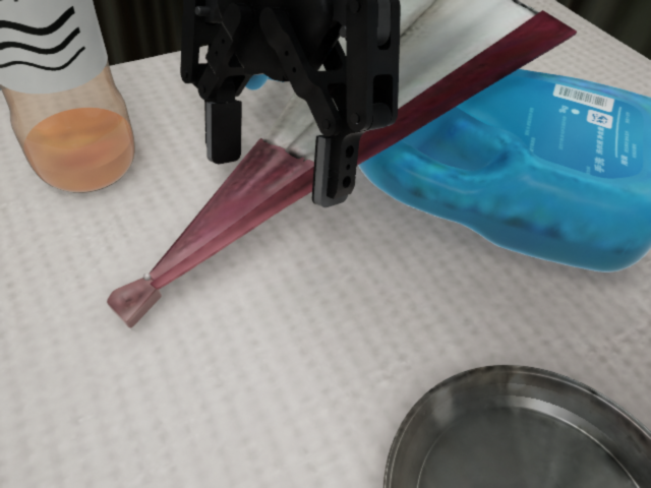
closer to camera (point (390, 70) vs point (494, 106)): point (390, 70)
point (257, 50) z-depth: 29.2 cm
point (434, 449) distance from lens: 26.6 cm
